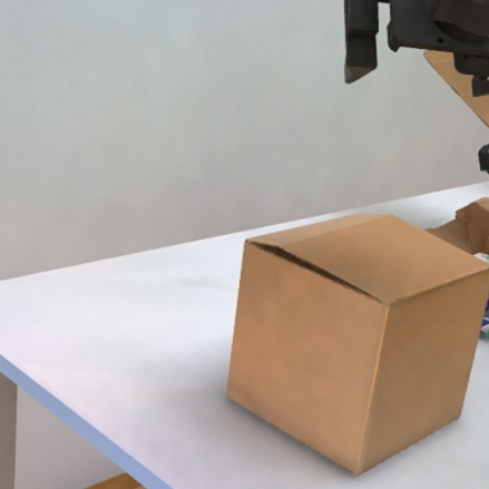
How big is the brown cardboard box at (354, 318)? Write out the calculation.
Actual size ≈ 22.3 cm
Opposite edges: (323, 455), (379, 214)
Apparent size = √((379 − 323)² + (455 − 214)²) = 247 px
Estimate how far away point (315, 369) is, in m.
0.718
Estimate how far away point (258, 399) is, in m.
0.771
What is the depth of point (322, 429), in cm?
72.6
